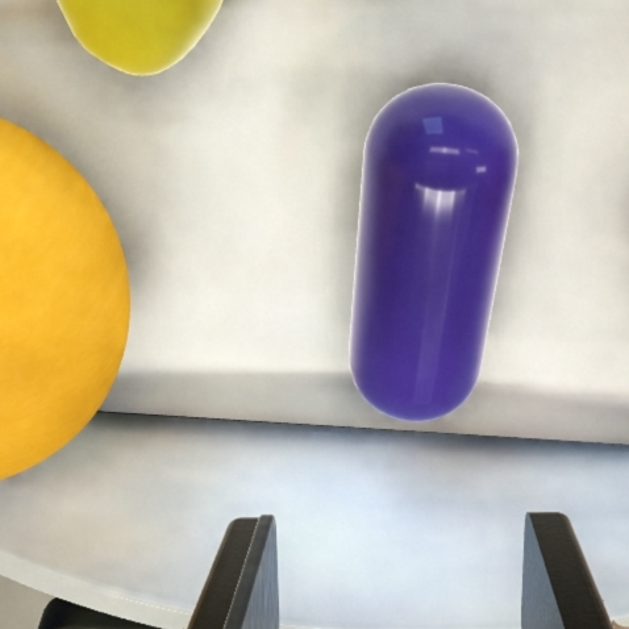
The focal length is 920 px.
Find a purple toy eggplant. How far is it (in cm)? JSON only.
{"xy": [423, 132], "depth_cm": 14.8}
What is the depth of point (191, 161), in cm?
17.6
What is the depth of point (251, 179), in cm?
17.9
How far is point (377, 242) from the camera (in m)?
0.16
